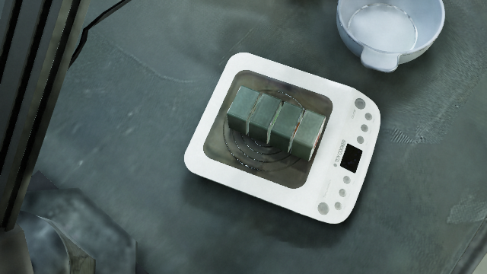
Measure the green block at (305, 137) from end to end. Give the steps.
Actual size ≈ 5.0 cm
Edge pixels: (298, 156), (316, 112)
Apparent size = √((316 - 298)² + (156 - 112)²) = 48 px
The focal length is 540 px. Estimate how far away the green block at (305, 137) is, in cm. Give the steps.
Depth = focal length · actual size / apparent size = 540 · 5.0 / 48 = 56.2 cm
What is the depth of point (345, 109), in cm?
57.5
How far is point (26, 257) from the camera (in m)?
0.380
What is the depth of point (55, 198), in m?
0.551
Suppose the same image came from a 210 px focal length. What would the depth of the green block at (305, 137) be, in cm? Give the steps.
Depth = focal length · actual size / apparent size = 210 · 5.0 / 48 = 21.9 cm
